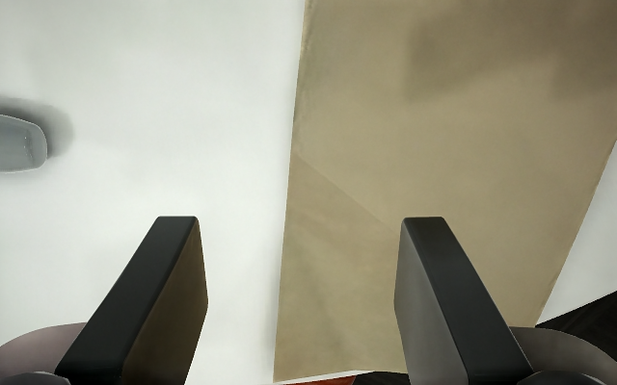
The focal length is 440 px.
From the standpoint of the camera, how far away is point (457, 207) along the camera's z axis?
0.156 m

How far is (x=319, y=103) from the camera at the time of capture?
0.141 m

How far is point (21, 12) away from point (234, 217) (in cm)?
9.1

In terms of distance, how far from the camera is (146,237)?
0.071 meters

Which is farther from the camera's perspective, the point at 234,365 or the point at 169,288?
the point at 234,365

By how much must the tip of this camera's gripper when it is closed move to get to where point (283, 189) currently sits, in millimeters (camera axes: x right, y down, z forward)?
(-8, -14, 71)

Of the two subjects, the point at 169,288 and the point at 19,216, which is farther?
the point at 19,216

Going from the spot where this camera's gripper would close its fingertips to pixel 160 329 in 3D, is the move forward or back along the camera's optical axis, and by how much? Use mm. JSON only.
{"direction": "back", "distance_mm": 26}

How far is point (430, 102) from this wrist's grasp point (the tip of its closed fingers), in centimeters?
8.0

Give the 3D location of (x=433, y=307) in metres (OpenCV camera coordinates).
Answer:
(0.017, 0.016, 0.060)

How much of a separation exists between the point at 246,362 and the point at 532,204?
0.133 metres

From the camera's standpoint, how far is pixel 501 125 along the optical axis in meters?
0.144

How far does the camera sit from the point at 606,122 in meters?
0.143

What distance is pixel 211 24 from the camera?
0.133 metres

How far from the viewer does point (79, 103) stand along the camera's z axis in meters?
0.143

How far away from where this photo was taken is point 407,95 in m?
0.139

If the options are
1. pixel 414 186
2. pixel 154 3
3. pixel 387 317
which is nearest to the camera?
pixel 154 3

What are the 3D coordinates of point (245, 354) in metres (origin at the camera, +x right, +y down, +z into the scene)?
(-0.027, 0.070, 0.189)

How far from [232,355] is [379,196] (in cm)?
9.7

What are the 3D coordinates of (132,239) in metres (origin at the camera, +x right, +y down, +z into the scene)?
(-0.066, 0.018, 0.165)

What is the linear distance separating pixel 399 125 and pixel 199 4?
2.85 inches

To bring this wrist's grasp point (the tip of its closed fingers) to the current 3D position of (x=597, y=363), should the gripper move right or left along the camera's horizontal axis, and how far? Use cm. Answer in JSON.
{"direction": "right", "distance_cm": 3.5}

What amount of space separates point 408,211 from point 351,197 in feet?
0.070

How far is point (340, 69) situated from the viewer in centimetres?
13.6

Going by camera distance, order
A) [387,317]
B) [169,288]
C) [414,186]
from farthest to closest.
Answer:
1. [387,317]
2. [414,186]
3. [169,288]

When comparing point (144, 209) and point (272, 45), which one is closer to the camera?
point (272, 45)

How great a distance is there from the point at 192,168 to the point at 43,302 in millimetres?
89
